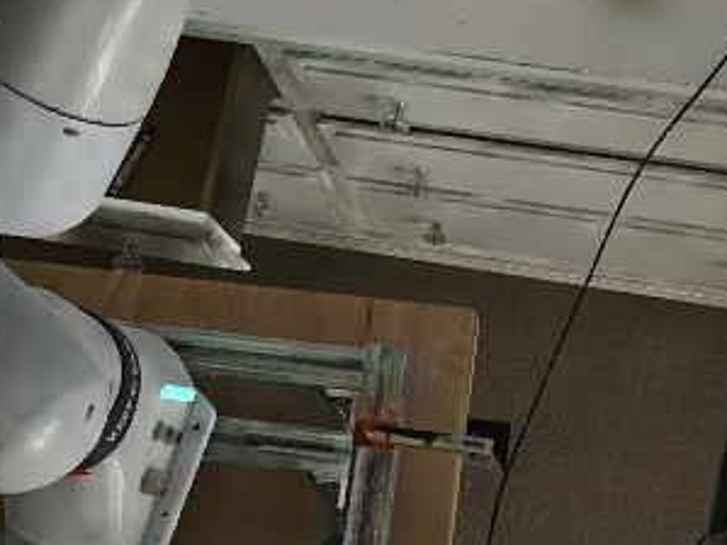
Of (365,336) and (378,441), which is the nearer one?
(378,441)

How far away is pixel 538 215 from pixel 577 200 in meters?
0.112

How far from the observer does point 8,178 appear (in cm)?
68.8

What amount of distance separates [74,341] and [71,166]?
0.414 feet

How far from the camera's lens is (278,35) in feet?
3.886

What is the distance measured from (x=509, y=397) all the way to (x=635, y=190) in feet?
1.883

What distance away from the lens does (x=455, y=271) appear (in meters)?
1.984

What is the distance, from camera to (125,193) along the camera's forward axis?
141.2 centimetres

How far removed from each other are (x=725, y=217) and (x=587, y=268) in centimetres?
45.2

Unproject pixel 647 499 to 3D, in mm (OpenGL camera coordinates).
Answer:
(433, -346, -1853)

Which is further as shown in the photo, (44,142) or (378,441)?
(378,441)

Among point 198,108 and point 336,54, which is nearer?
point 336,54

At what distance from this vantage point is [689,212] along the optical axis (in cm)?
147.7

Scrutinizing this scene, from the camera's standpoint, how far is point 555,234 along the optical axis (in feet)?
5.578

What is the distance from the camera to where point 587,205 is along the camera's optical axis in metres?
1.529

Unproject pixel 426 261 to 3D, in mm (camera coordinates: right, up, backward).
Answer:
(102, 18, -1995)

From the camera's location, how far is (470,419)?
1.834 m

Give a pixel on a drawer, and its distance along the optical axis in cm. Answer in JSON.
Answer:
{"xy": [344, 91], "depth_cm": 132.6}
